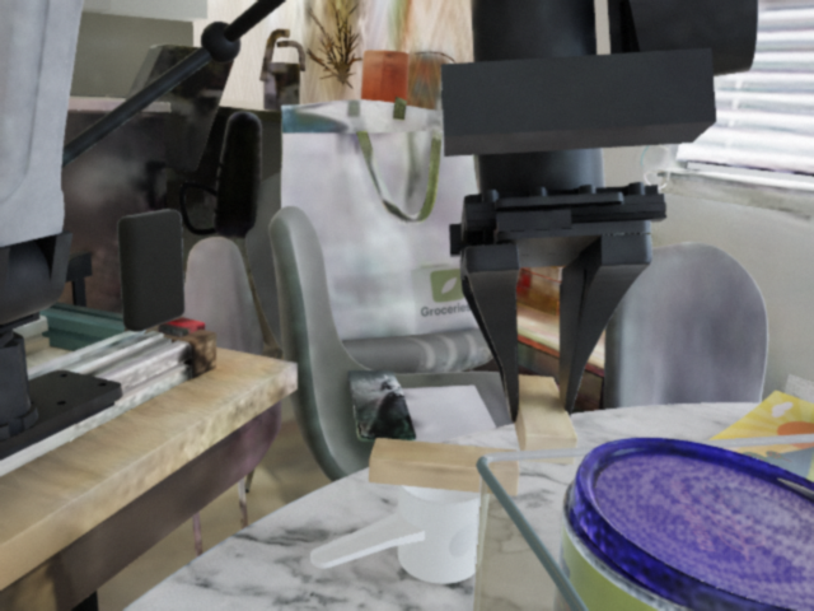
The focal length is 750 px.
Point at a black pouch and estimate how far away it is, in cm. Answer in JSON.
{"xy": [382, 410], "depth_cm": 121.9}
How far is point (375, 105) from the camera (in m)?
1.705
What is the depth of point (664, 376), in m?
1.020
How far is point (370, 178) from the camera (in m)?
1.517
